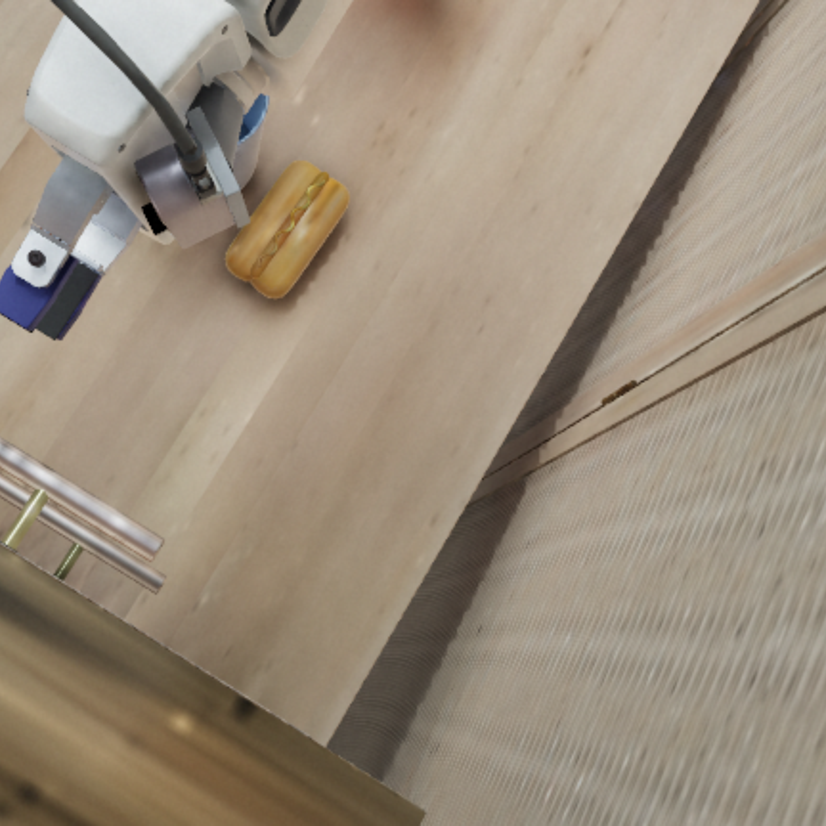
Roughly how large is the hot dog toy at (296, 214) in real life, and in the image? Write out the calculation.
Physical span ≈ 9.2 cm
Edges: (250, 281), (326, 173)
Apparent span = √((326 − 250)² + (281 − 173)²) = 132 px
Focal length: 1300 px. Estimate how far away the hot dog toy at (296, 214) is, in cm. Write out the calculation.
Depth = focal length × physical span / apparent span = 1300 × 9.2 / 132 = 90.6 cm
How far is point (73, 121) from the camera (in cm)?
43.2
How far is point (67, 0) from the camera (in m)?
0.397
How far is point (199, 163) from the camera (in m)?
0.435
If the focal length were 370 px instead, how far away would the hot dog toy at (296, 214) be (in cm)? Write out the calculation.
Depth = focal length × physical span / apparent span = 370 × 9.2 / 132 = 25.8 cm
